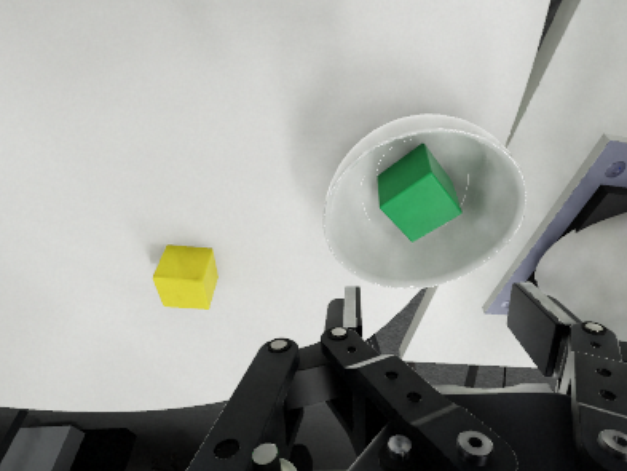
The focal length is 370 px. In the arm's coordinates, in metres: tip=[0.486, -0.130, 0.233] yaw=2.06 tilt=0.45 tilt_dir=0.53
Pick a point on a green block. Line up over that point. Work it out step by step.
Green block: at (431, 193)
Going straight down, the gripper lands at: (392, 125)
Offset right in the picture ≈ 0.030 m
Offset up in the picture ≈ -0.040 m
Picture right, in the arm's axes = (cos(yaw), sin(yaw)) = (cos(2.06), sin(2.06)) = (-0.470, 0.883)
Picture up, in the arm's axes = (-sin(yaw), cos(yaw)) = (-0.883, -0.470)
Move = offset right × picture right + offset up × picture up = 0.030 × (-0.470, 0.883) + (-0.040) × (-0.883, -0.470) = (0.021, 0.045) m
New position = tip + move = (0.486, -0.130) + (0.021, 0.045) = (0.507, -0.085) m
Length of the move = √(0.021² + 0.045²) = 0.050 m
Lined up before moving (within 0.02 m)? 0.050 ≥ 0.02, so no
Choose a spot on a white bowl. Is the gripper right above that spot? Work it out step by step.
White bowl: at (487, 197)
Going straight down, the gripper lands at: (392, 125)
Offset right in the picture ≈ 0.085 m
Offset up in the picture ≈ -0.060 m
Picture right, in the arm's axes = (cos(yaw), sin(yaw)) = (cos(2.06), sin(2.06)) = (-0.470, 0.883)
Picture up, in the arm's axes = (-sin(yaw), cos(yaw)) = (-0.883, -0.470)
Move = offset right × picture right + offset up × picture up = 0.085 × (-0.470, 0.883) + (-0.060) × (-0.883, -0.470) = (0.013, 0.103) m
New position = tip + move = (0.486, -0.130) + (0.013, 0.103) = (0.499, -0.027) m
Length of the move = √(0.013² + 0.103²) = 0.104 m
Lined up (within 0.02 m)? 0.104 ≥ 0.02, so no
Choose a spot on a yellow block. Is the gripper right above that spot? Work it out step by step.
Yellow block: at (181, 273)
Going straight down, the gripper lands at: (392, 125)
Offset right in the picture ≈ -0.209 m
Offset up in the picture ≈ -0.139 m
Picture right, in the arm's axes = (cos(yaw), sin(yaw)) = (cos(2.06), sin(2.06)) = (-0.470, 0.883)
Picture up, in the arm's axes = (-sin(yaw), cos(yaw)) = (-0.883, -0.470)
Move = offset right × picture right + offset up × picture up = -0.209 × (-0.470, 0.883) + (-0.139) × (-0.883, -0.470) = (0.221, -0.119) m
New position = tip + move = (0.486, -0.130) + (0.221, -0.119) = (0.707, -0.249) m
Length of the move = √(0.221² + (-0.119)²) = 0.251 m
Lined up (within 0.02 m)? 0.251 ≥ 0.02, so no
